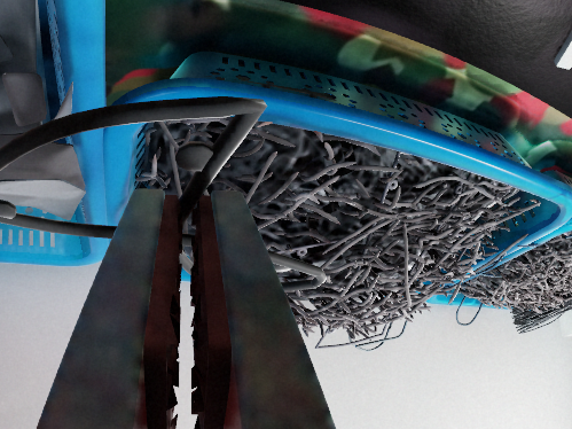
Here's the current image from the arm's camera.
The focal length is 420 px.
The surface at (428, 321) lies at a distance from the surface at (249, 18) of about 34.3 cm.
Measured from the camera, the surface at (29, 369) is 25.5 cm away.
From where the picture was taken, the surface at (352, 418) is about 33.7 cm away.
Depth comparison of the surface at (183, 241) and the surface at (428, 321): the farther is the surface at (428, 321).
The surface at (249, 18) lies at roughly 18.3 cm from the camera.
From the lens, the surface at (127, 23) is about 17.4 cm away.
The straight-line distance between the surface at (127, 23) and the surface at (29, 369) is 25.5 cm.
